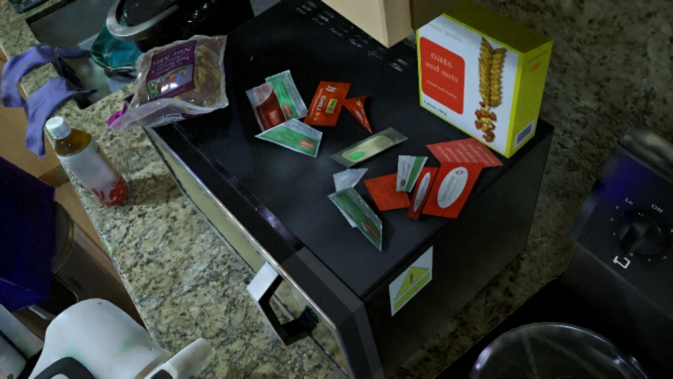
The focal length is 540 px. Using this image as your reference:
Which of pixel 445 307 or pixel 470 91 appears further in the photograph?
pixel 445 307

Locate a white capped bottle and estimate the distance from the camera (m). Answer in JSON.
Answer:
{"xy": [68, 151], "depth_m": 0.927}

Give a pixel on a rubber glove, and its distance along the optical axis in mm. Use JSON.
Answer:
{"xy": [36, 108], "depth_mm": 1268}

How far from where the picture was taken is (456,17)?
1.732ft

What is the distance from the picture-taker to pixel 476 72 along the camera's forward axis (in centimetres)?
55.2

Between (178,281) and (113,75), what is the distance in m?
0.852

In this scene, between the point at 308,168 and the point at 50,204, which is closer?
the point at 308,168

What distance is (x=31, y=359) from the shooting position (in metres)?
0.720

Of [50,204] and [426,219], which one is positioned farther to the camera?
[50,204]

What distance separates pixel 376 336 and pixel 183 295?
415 millimetres

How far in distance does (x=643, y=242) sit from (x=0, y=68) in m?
2.056

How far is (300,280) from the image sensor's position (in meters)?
0.560

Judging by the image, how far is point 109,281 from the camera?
57.29 inches

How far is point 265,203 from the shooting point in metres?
0.624

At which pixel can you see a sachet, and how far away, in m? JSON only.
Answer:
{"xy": [295, 110], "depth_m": 0.703}

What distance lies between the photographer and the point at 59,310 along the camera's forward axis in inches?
50.74

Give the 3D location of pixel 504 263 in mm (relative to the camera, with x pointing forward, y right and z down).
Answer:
(807, 250, 110)

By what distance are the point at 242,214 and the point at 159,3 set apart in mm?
464

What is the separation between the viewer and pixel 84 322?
0.643 m

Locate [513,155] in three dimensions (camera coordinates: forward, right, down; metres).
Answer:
(0.608, 0.198, -0.038)
